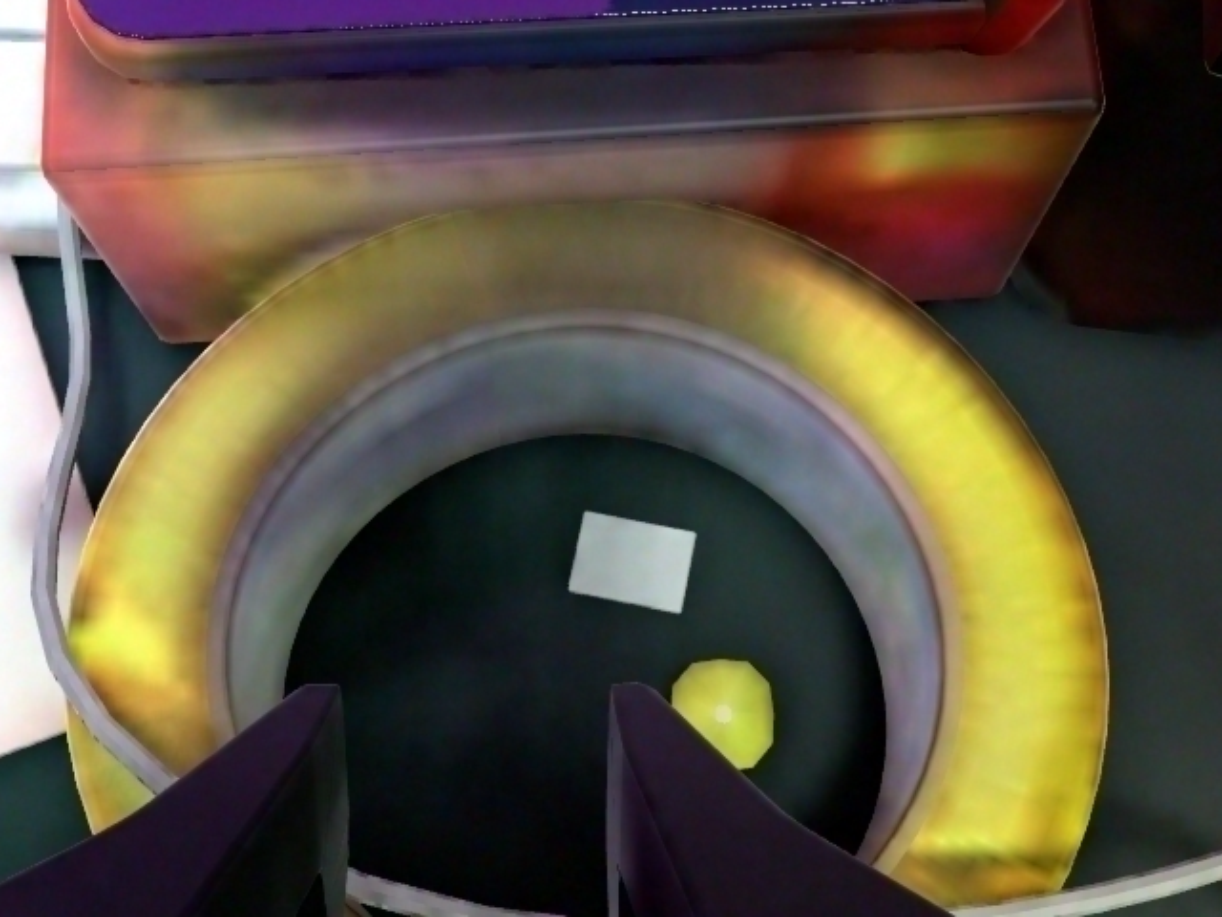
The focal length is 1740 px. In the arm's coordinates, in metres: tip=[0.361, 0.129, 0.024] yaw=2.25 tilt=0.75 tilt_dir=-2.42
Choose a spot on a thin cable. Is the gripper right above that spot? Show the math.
Thin cable: pixel (42, 589)
Where the gripper would land: (531, 840)
Gap right in the image ≈ -0.051 m
Gap up in the image ≈ 0.023 m
Image right, in the arm's axes = (cos(yaw), sin(yaw)) = (cos(2.25), sin(2.25)) = (-0.628, 0.778)
Image up, in the arm's axes = (-sin(yaw), cos(yaw)) = (-0.778, -0.628)
Move = gap right × image right + gap up × image up = -0.051 × (-0.628, 0.778) + 0.023 × (-0.778, -0.628) = (0.014, -0.054) m
Goal = tip + move = (0.361, 0.129) + (0.014, -0.054) = (0.375, 0.075) m
Length of the move = √(0.014² + (-0.054)²) = 0.056 m
Lined up (within 0.02 m)? 0.056 ≥ 0.02, so no
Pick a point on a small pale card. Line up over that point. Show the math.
Small pale card: pixel (619, 554)
Where the gripper would land: (531, 840)
Gap right in the image ≈ 0.012 m
Gap up in the image ≈ 0.035 m
Image right, in the arm's axes = (cos(yaw), sin(yaw)) = (cos(2.25), sin(2.25)) = (-0.628, 0.778)
Image up, in the arm's axes = (-sin(yaw), cos(yaw)) = (-0.778, -0.628)
Move = gap right × image right + gap up × image up = 0.012 × (-0.628, 0.778) + 0.035 × (-0.778, -0.628) = (-0.035, -0.013) m
Goal = tip + move = (0.361, 0.129) + (-0.035, -0.013) = (0.326, 0.116) m
Length of the move = √((-0.035)² + (-0.013)²) = 0.037 m
Lined up before the move (within 0.02 m)? 0.037 ≥ 0.02, so no
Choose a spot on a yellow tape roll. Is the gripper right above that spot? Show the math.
Yellow tape roll: pixel (233, 585)
Where the gripper would land: (531, 840)
Gap right in the image ≈ -0.030 m
Gap up in the image ≈ 0.024 m
Image right, in the arm's axes = (cos(yaw), sin(yaw)) = (cos(2.25), sin(2.25)) = (-0.628, 0.778)
Image up, in the arm's axes = (-sin(yaw), cos(yaw)) = (-0.778, -0.628)
Move = gap right × image right + gap up × image up = -0.030 × (-0.628, 0.778) + 0.024 × (-0.778, -0.628) = (0.000, -0.038) m
Goal = tip + move = (0.361, 0.129) + (0.000, -0.038) = (0.361, 0.091) m
Length of the move = √(0.000² + (-0.038)²) = 0.038 m
Lined up (within 0.02 m)? 0.038 ≥ 0.02, so no
